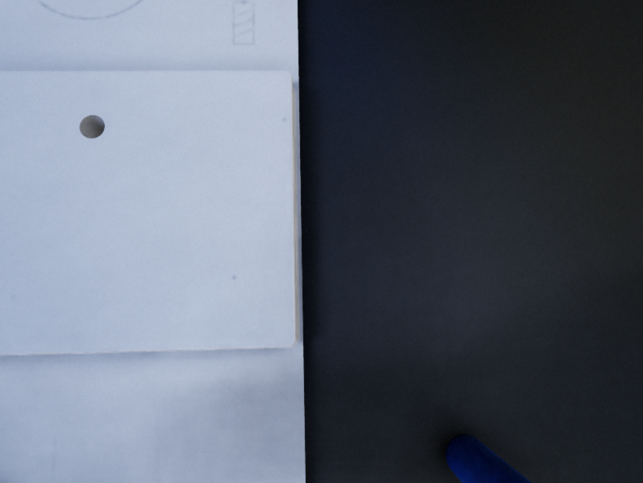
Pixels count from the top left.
Give me the depth of the spot at (272, 32). (Unit: centimetres) Return JSON. -> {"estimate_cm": 17.6}
Camera-to-spot at (323, 267) range? (Unit: centimetres) Return JSON. -> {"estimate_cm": 16.8}
If I'm looking through this camera, how far away is the spot at (435, 304)? (Unit: centimetres) Return JSON. -> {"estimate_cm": 16.7}
Guess how far the spot at (209, 87) is from the lens. (Unit: centimetres) Return JSON. -> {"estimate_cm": 15.6}
distance camera the spot at (546, 179)
(Unit: centimetres) Return JSON. -> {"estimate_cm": 17.7}
How far is the spot at (47, 102) away from the spot at (202, 34)? (Unit: centimetres) Return JSON. -> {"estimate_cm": 6.7}
Say the depth of the spot at (47, 102). (Unit: centimetres) Return JSON. -> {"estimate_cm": 15.3}
